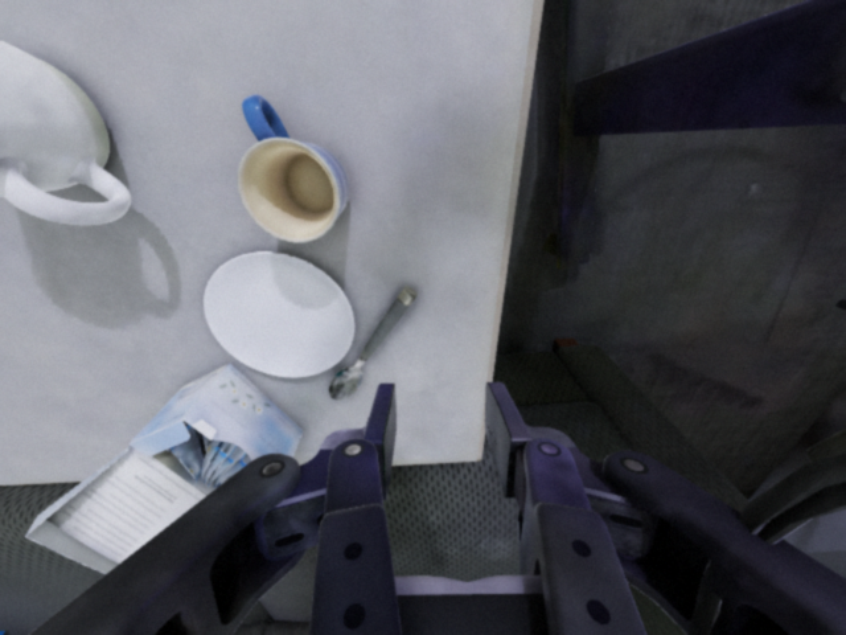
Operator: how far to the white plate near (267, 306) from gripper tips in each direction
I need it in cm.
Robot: 16.0cm to the left, 0.1cm up, 17.8cm forward
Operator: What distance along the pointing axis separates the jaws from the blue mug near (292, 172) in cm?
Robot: 14.7cm
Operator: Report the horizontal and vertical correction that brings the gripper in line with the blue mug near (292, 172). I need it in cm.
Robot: 11.0cm to the left, 11.6cm up
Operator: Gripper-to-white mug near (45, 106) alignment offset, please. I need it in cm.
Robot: 23.1cm to the left, 14.2cm up
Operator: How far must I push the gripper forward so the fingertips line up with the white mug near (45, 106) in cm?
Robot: 9.3cm
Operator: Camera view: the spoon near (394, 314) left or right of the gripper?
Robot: Left
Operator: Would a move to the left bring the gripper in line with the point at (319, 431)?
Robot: Yes
